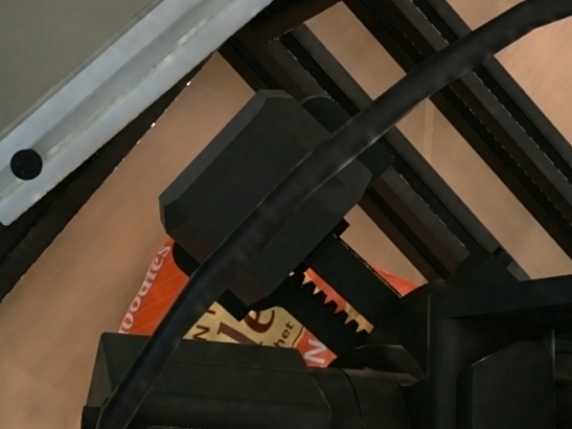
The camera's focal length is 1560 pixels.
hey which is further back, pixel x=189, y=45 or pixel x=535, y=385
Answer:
pixel x=189, y=45
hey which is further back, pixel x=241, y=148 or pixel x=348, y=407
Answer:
pixel x=241, y=148
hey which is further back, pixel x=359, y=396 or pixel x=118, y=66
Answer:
pixel x=118, y=66
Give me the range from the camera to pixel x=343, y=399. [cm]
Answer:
29.2
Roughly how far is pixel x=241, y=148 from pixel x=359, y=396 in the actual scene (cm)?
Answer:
10.1
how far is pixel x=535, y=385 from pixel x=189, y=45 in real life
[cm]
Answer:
18.7
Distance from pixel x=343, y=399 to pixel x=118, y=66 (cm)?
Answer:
16.9
